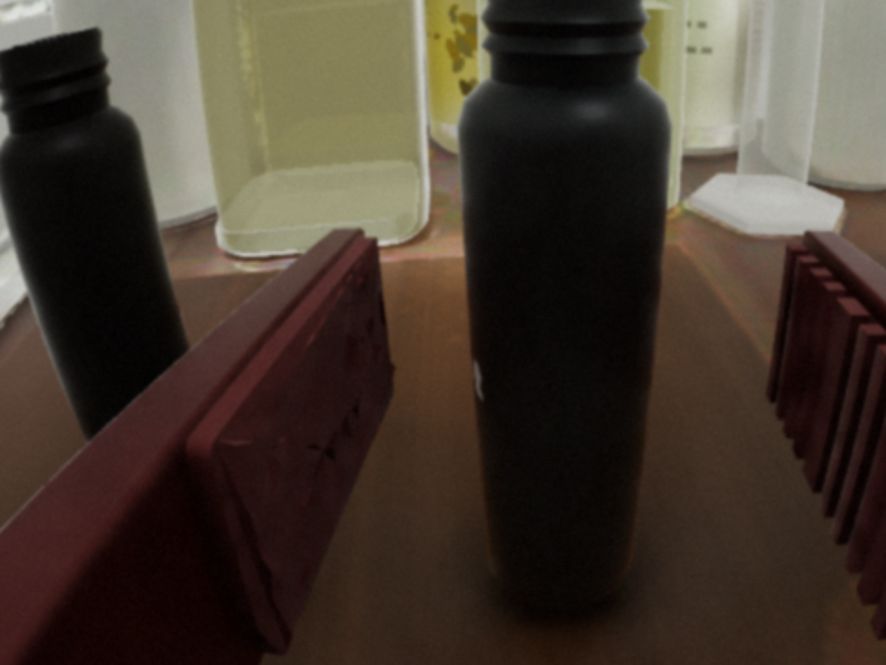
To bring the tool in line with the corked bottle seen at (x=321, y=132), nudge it left.
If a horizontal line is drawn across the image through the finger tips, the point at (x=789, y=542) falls below it.
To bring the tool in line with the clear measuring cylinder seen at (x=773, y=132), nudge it right.
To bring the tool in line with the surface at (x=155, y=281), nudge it left.
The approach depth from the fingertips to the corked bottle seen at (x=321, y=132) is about 5.0 inches.
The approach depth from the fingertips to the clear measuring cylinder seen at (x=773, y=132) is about 6.4 inches.
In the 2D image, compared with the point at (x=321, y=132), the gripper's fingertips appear lower.
